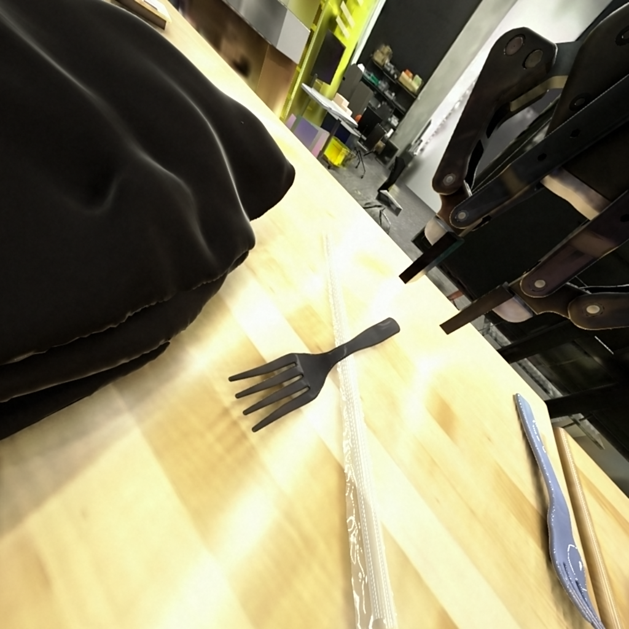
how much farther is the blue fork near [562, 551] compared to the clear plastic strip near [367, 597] That's about 6.4 centimetres.
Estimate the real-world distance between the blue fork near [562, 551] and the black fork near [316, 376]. The distance is about 19.7 centimetres.
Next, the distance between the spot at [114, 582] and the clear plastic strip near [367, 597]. They're about 7.8 centimetres apart.
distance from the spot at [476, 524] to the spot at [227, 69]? Roughly 65.1 centimetres in a straight line.
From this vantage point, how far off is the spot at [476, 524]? That's 12.3 centimetres.
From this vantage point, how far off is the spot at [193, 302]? Close to 7.7 centimetres.
